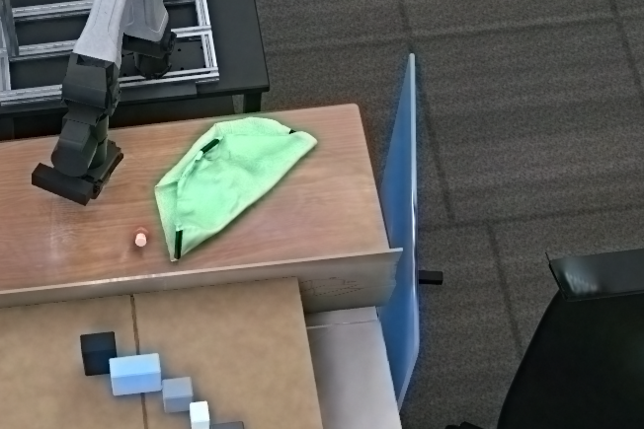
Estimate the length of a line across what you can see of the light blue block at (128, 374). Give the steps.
Physical span ≈ 7.1 cm
Edges: (110, 377), (160, 371)
Span in pixels = sqrt((160 - 110)^2 + (377 - 371)^2) = 50 px
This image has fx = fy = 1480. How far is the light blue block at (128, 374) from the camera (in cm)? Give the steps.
Depth = focal length * physical span / span in pixels = 1480 * 7.1 / 50 = 210.2 cm
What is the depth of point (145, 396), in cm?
213.2
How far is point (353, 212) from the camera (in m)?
2.389
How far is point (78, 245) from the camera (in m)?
2.364
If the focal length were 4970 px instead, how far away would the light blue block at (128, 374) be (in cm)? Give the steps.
Depth = focal length * physical span / span in pixels = 4970 * 7.1 / 50 = 705.7 cm
